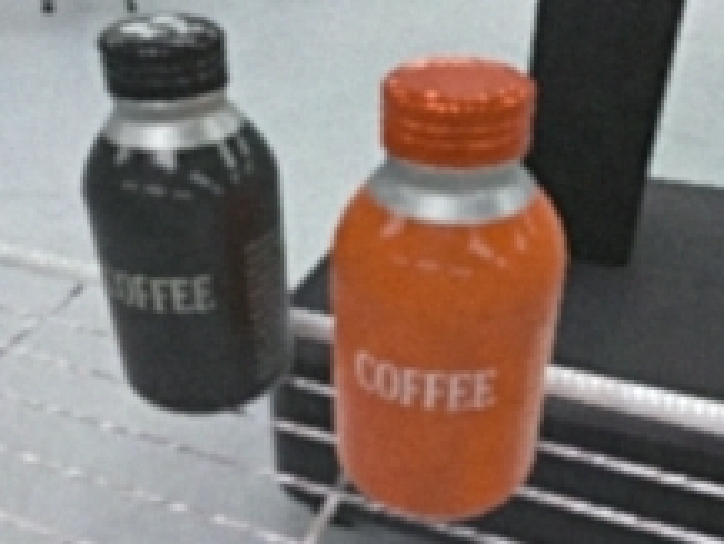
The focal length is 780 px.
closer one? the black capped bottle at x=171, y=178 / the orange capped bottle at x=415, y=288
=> the orange capped bottle
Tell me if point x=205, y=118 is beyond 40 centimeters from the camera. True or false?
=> false
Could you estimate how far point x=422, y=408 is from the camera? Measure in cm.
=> 20.8 centimeters
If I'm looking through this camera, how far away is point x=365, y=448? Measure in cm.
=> 22.7 centimeters
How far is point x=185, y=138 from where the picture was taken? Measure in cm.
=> 23.3 centimeters
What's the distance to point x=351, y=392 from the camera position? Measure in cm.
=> 22.2 centimeters
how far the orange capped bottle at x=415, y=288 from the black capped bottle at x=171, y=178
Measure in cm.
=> 8.5 centimeters
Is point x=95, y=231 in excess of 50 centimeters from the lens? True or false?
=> false
